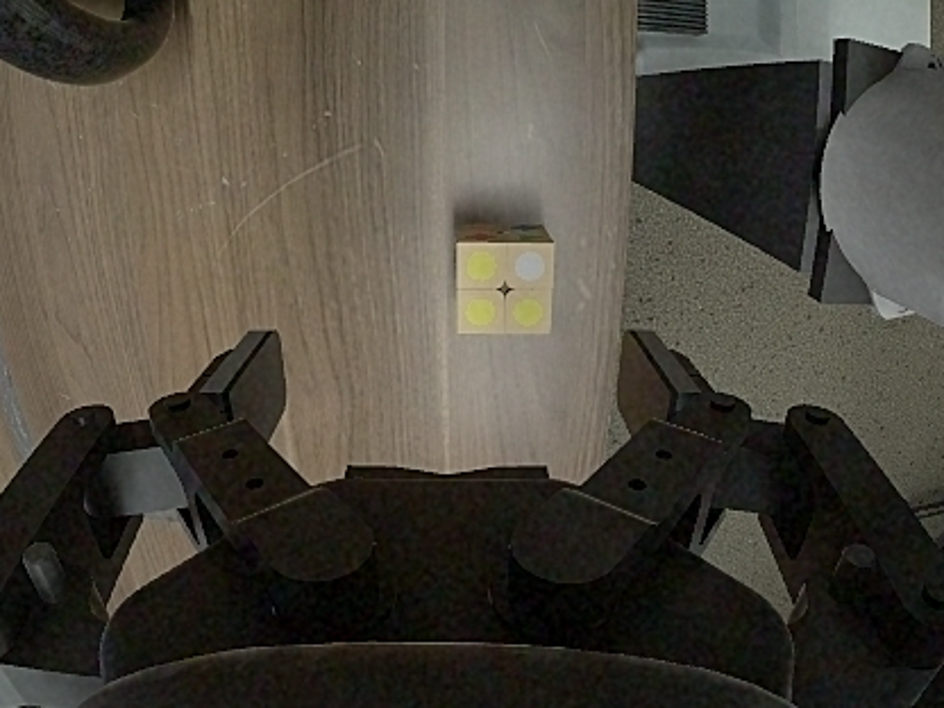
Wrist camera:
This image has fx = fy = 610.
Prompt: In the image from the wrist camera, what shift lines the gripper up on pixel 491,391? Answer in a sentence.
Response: Shift 22 mm to the right and 114 mm down.

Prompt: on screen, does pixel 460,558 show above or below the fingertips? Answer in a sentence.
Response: In the picture, pixel 460,558 is below the fingertips.

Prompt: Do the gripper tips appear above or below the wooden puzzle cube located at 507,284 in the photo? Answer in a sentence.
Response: In the photo, the gripper tips are below the wooden puzzle cube located at 507,284.

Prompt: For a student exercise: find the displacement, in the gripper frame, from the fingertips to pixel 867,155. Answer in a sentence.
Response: I'd say 234 mm to the right, 53 mm up and 156 mm forward.

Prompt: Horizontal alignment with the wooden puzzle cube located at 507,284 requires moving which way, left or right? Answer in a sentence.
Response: The answer is right.

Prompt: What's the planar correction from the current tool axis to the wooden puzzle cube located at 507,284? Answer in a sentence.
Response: The in-plane displacement from the gripper axis to the wooden puzzle cube located at 507,284 amounts to 27 mm to the right and 28 mm down.

